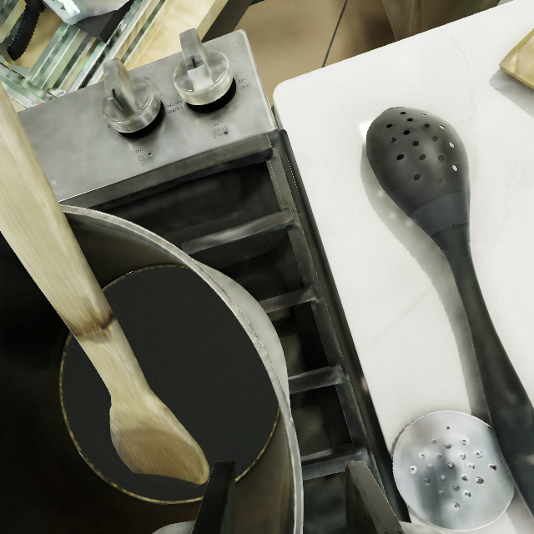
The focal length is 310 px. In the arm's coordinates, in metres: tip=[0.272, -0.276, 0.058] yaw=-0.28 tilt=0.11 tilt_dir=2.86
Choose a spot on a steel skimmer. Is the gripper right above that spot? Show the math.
Steel skimmer: at (495, 498)
Going straight down, the gripper lands at: (291, 453)
Offset right in the picture ≈ 0.145 m
Offset up in the picture ≈ -0.081 m
Picture right, in the arm's axes = (cos(yaw), sin(yaw)) = (cos(-0.28), sin(-0.28)) = (0.961, -0.276)
Picture up, in the arm's axes = (-sin(yaw), cos(yaw)) = (0.276, 0.961)
Move = offset right × picture right + offset up × picture up = 0.145 × (0.961, -0.276) + (-0.081) × (0.276, 0.961) = (0.117, -0.118) m
Target = tip + move = (0.272, -0.276) + (0.117, -0.118) = (0.389, -0.394) m
Length of the move = √(0.117² + (-0.118)²) = 0.166 m
Lined up (within 0.02 m)? 0.166 ≥ 0.02, so no
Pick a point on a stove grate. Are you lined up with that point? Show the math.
Stove grate: at (246, 151)
Going straight down, the gripper lands at: (291, 453)
Offset right in the picture ≈ -0.036 m
Offset up in the picture ≈ 0.176 m
Picture right, in the arm's axes = (cos(yaw), sin(yaw)) = (cos(-0.28), sin(-0.28)) = (0.961, -0.276)
Picture up, in the arm's axes = (-sin(yaw), cos(yaw)) = (0.276, 0.961)
Move = offset right × picture right + offset up × picture up = -0.036 × (0.961, -0.276) + 0.176 × (0.276, 0.961) = (0.014, 0.179) m
Target = tip + move = (0.272, -0.276) + (0.014, 0.179) = (0.286, -0.097) m
Length of the move = √(0.014² + 0.179²) = 0.180 m
Lined up (within 0.02 m)? 0.180 ≥ 0.02, so no
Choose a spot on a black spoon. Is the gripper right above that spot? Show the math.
Black spoon: at (427, 212)
Going straight down, the gripper lands at: (291, 453)
Offset right in the picture ≈ 0.095 m
Offset up in the picture ≈ 0.126 m
Picture right, in the arm's axes = (cos(yaw), sin(yaw)) = (cos(-0.28), sin(-0.28)) = (0.961, -0.276)
Picture up, in the arm's axes = (-sin(yaw), cos(yaw)) = (0.276, 0.961)
Move = offset right × picture right + offset up × picture up = 0.095 × (0.961, -0.276) + 0.126 × (0.276, 0.961) = (0.126, 0.095) m
Target = tip + move = (0.272, -0.276) + (0.126, 0.095) = (0.398, -0.181) m
Length of the move = √(0.126² + 0.095²) = 0.158 m
Lined up (within 0.02 m)? 0.158 ≥ 0.02, so no
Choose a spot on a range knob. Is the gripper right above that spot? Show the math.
Range knob: at (124, 90)
Going straight down, the gripper lands at: (291, 453)
Offset right in the picture ≈ -0.137 m
Offset up in the picture ≈ 0.232 m
Picture right, in the arm's axes = (cos(yaw), sin(yaw)) = (cos(-0.28), sin(-0.28)) = (0.961, -0.276)
Picture up, in the arm's axes = (-sin(yaw), cos(yaw)) = (0.276, 0.961)
Move = offset right × picture right + offset up × picture up = -0.137 × (0.961, -0.276) + 0.232 × (0.276, 0.961) = (-0.068, 0.261) m
Target = tip + move = (0.272, -0.276) + (-0.068, 0.261) = (0.204, -0.015) m
Length of the move = √((-0.068)² + 0.261²) = 0.270 m
Lined up (within 0.02 m)? 0.270 ≥ 0.02, so no
